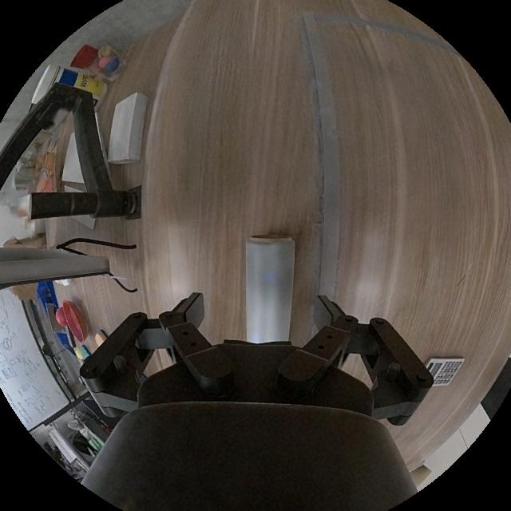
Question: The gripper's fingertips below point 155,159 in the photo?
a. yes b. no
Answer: a

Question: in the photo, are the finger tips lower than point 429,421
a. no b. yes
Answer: a

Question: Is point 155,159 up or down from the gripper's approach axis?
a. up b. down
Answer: a

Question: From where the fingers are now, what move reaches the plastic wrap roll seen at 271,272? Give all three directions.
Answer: 1.0 cm right, 1.9 cm up and 2.3 cm forward

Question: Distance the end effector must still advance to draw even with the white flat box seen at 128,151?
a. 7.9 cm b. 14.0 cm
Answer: b

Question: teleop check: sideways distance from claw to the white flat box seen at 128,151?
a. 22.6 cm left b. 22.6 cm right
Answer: a

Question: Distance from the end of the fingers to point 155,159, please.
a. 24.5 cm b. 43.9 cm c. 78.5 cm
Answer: a

